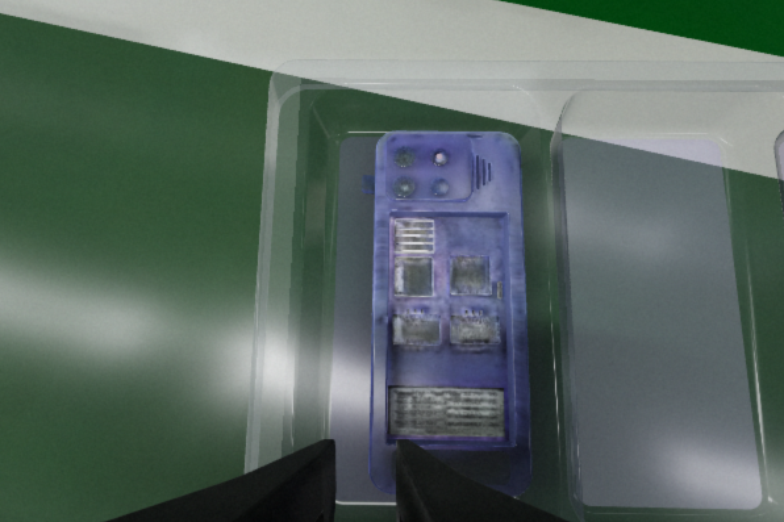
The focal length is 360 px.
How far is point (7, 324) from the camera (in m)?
0.142
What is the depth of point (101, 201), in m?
0.149
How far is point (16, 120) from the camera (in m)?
0.154
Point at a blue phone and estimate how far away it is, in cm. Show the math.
Position in the image: (455, 264)
Opposite edges: (372, 316), (526, 312)
Size in the image = sqrt((526 - 372)^2 + (316 - 312)^2) = 154 px
Real size ≈ 5.3 cm
Depth = focal length * real size / size in the image = 360 * 5.3 / 154 = 12.4 cm
